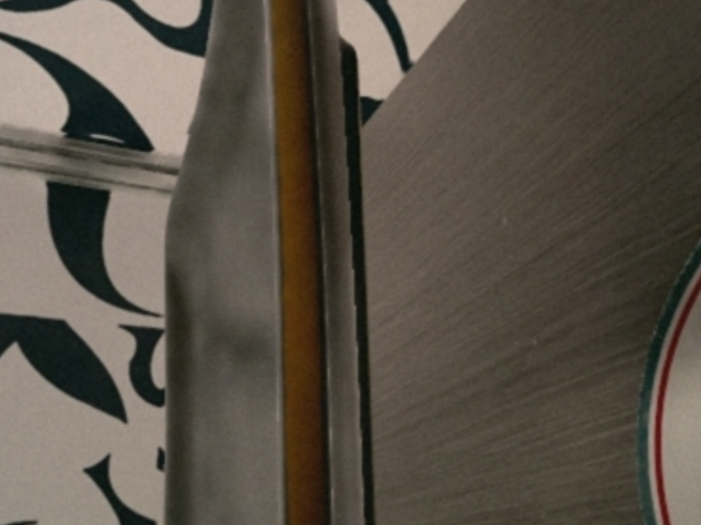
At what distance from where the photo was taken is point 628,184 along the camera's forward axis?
0.337 meters

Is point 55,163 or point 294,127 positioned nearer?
point 294,127

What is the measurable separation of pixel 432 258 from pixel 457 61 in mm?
125

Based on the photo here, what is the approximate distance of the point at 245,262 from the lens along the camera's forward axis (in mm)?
182

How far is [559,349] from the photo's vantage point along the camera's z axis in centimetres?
36.1

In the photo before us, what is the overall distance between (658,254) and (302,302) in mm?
275

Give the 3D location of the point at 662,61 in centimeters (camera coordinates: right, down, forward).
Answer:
(13.2, -8.5, 32.9)

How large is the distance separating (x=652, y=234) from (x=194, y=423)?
0.667 ft

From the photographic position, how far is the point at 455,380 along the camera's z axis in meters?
0.439

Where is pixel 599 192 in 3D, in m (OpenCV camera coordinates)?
(0.114, -0.032, 0.352)

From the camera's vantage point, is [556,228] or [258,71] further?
[556,228]

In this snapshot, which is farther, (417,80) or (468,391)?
(417,80)

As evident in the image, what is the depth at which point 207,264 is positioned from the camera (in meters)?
0.238

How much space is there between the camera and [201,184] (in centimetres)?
22.5

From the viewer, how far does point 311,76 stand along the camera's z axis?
8.3cm

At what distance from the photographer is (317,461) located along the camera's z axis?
7.0 centimetres

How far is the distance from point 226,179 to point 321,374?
0.445 ft
